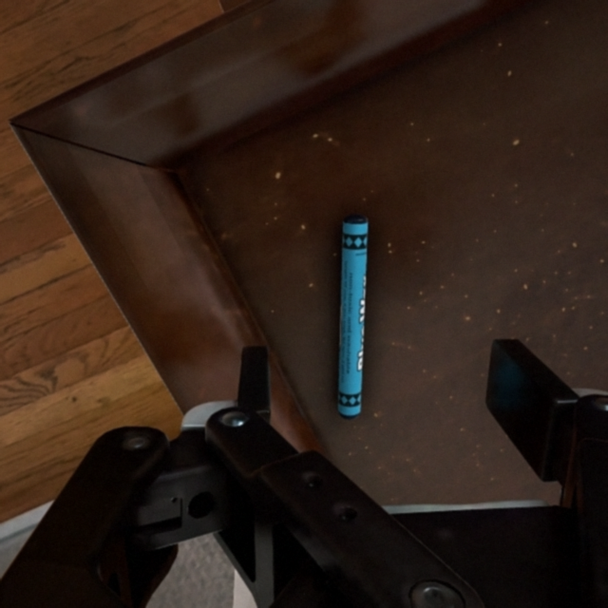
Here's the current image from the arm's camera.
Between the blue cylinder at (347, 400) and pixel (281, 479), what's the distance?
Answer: Approximately 12.9 centimeters.
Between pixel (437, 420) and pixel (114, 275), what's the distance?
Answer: Approximately 13.4 centimeters.
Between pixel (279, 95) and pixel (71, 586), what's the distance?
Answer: Approximately 14.0 centimeters.
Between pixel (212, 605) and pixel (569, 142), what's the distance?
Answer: Approximately 109.4 centimeters.
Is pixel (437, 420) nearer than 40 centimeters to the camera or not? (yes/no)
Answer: yes
